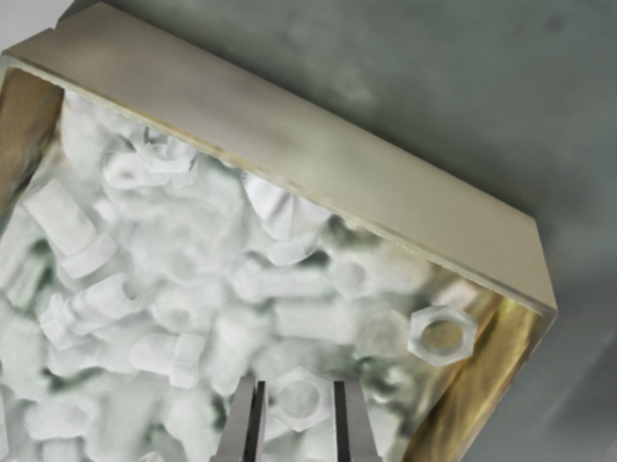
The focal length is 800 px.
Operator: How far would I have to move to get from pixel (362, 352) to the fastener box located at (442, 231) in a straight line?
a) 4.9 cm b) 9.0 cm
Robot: a
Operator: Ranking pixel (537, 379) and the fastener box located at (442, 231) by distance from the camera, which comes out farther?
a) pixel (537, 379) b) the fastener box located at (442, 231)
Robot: a
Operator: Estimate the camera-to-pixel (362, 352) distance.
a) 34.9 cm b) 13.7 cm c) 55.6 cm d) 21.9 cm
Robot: d
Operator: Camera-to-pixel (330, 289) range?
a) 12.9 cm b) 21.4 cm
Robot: b
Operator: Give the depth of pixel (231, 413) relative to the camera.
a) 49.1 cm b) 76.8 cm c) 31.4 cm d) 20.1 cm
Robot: d
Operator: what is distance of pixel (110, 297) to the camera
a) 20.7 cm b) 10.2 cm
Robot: a
